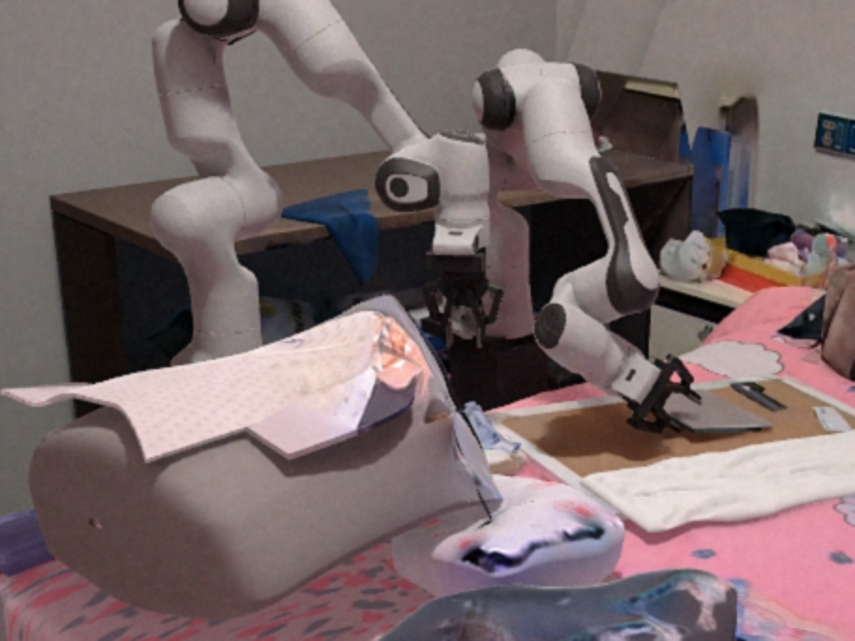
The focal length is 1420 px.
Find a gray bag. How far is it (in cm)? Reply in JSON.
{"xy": [248, 527], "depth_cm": 155.3}
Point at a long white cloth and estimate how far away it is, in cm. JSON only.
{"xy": [790, 478], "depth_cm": 217.1}
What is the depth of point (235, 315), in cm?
233.3
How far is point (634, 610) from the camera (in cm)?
158.9
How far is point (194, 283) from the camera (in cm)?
231.5
